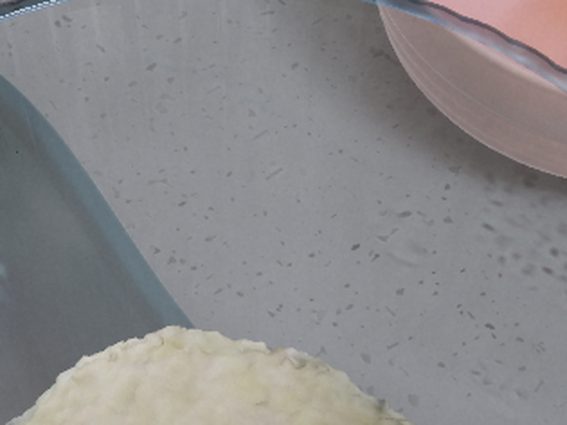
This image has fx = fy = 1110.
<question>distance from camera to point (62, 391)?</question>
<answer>Close to 13.9 cm.</answer>
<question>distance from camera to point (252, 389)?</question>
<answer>Close to 13.7 cm.</answer>
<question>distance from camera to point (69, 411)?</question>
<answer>Close to 13.6 cm.</answer>
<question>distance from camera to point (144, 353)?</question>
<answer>Close to 13.9 cm.</answer>
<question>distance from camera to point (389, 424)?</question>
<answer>Close to 13.7 cm.</answer>
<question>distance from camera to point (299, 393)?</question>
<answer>Close to 13.8 cm.</answer>
